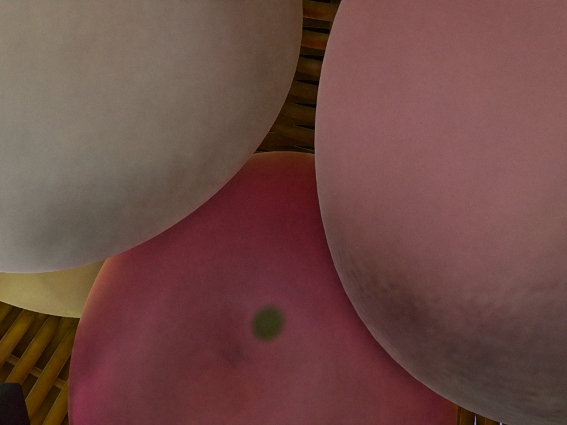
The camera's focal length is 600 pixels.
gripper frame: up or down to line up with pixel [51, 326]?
down

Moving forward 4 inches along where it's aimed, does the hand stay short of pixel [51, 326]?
No

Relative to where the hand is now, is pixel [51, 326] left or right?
left

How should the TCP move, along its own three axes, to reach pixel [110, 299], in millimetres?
left 28 / up 20 / forward 6

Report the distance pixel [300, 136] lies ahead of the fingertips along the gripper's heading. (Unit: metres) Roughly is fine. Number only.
0.05

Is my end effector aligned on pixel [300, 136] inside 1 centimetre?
No

